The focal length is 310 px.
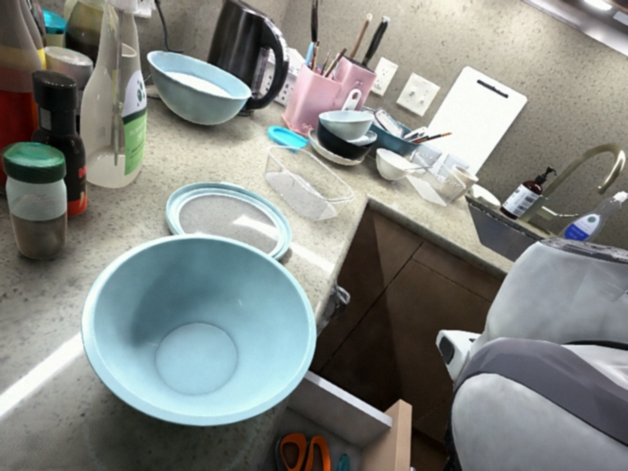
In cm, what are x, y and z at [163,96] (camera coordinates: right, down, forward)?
(-30.8, -28.6, 63.8)

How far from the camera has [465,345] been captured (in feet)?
1.064

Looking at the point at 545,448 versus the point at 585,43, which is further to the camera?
the point at 585,43

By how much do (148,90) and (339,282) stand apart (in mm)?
728

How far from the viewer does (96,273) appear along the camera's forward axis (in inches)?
13.04

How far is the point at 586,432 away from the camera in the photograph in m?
0.120

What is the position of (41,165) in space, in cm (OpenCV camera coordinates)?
(-22.8, -5.9, 26.0)

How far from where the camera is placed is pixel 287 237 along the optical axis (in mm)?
507

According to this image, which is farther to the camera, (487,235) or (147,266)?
(487,235)

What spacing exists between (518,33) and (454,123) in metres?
0.325

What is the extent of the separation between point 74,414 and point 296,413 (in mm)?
278

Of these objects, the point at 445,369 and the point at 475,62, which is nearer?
the point at 445,369

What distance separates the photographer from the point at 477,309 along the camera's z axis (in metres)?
0.882

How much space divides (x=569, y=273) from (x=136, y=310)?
0.349m

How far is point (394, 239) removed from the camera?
85.6 centimetres

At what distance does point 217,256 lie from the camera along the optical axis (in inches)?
13.18

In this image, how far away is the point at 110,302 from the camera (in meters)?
0.251
